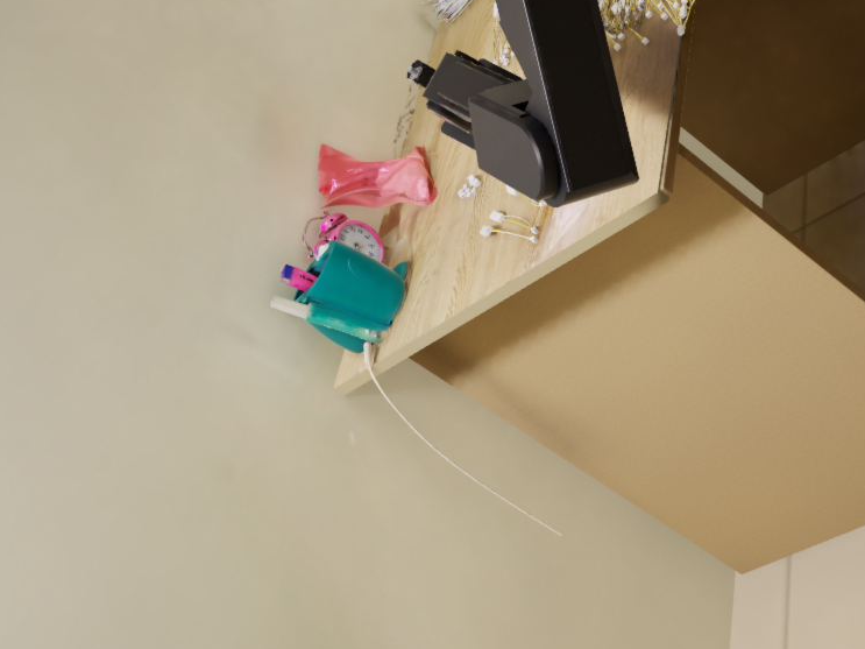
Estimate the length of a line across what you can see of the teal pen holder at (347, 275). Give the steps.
Physical size ≈ 11.9 cm
Edges: (328, 338), (369, 256)
Size in the image = √((369 − 328)² + (338 − 256)²) = 92 px
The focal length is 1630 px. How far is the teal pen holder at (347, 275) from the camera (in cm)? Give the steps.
Distance from the camera = focal length × physical size ÷ size in the image = 1630 × 11.9 ÷ 92 = 210.8 cm
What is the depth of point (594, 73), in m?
1.559
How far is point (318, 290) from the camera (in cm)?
209.4
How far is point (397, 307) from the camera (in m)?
2.130
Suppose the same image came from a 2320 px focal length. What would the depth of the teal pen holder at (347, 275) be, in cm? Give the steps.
Distance from the camera = focal length × physical size ÷ size in the image = 2320 × 11.9 ÷ 92 = 300.1 cm
